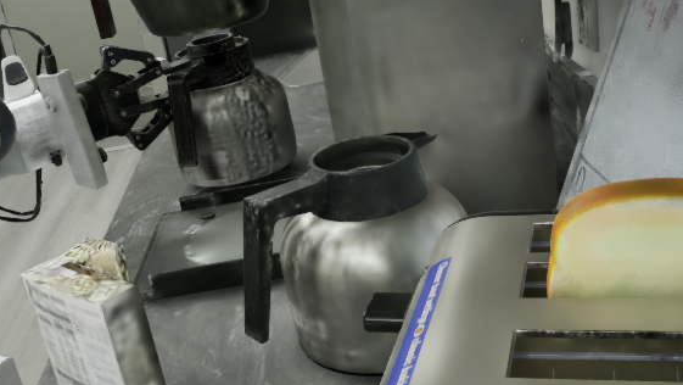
Q: Find the depth of the silver coffee pot near x=229, y=129.
A: 1.115 meters
Q: The tall rectangular box near x=104, y=370 is how far from the camera?
A: 0.576 meters
Q: Checking: how far is the silver coffee pot near x=229, y=129 from point x=158, y=221?
A: 0.145 meters
Q: Of point x=140, y=178 and point x=462, y=211, which sits deeper in the scene?
A: Point x=140, y=178
Q: Report the depth value at point x=135, y=216.
A: 1.136 meters
